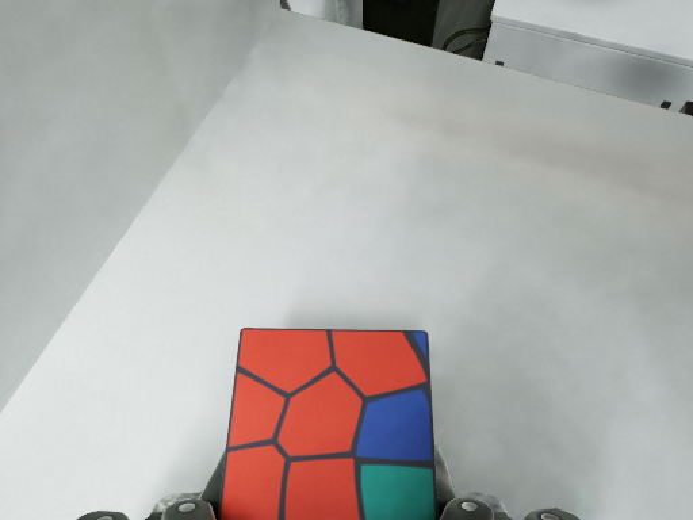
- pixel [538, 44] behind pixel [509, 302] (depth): 308 mm
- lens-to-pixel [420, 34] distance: 1029 mm
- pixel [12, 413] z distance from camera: 222 mm
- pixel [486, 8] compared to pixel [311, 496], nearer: Pixel [311, 496]
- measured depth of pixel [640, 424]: 219 mm
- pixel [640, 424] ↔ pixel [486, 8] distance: 1119 mm
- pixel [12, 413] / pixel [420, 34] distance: 966 mm
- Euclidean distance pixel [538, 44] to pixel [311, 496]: 520 mm
